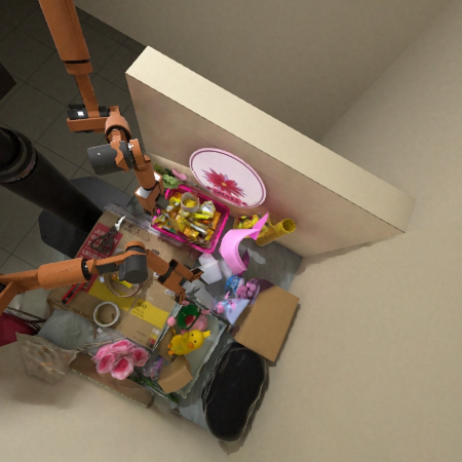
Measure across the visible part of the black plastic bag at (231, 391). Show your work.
Real size ≈ 19.9 cm
Opposite edges: (206, 380), (255, 402)
Size in the image = √((255 - 206)² + (402 - 380)²) = 54 px
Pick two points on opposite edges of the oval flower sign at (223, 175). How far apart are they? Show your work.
Real size ≈ 28.4 cm
Opposite edges: (192, 154), (262, 201)
Size in the image = √((262 - 192)² + (201 - 154)²) = 84 px
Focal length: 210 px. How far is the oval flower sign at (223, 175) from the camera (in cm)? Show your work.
Depth = focal length · real size / size in the image = 210 · 28.4 / 84 = 71.0 cm
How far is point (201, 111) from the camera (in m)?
0.55
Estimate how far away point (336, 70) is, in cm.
140.9
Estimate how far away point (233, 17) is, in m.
1.44
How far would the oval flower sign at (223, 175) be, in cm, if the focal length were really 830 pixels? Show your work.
Depth = focal length · real size / size in the image = 830 · 28.4 / 84 = 280.6 cm
